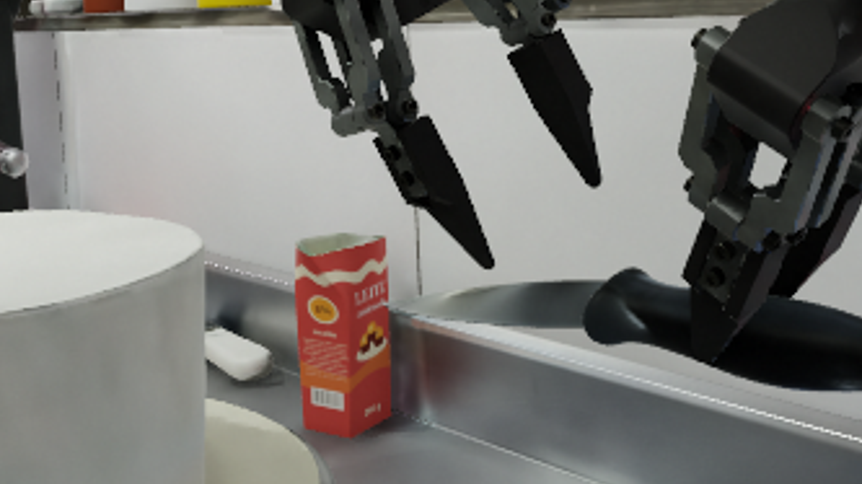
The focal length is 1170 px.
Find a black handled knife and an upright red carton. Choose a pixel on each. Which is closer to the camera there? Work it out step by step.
Black handled knife: at (622, 301), depth ≈ 38.4 cm
Upright red carton: at (345, 298), depth ≈ 82.8 cm
Comparison: 38.4 < 82.8
Answer: black handled knife
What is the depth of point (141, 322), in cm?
40.1
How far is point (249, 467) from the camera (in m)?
0.489
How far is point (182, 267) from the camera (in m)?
0.424
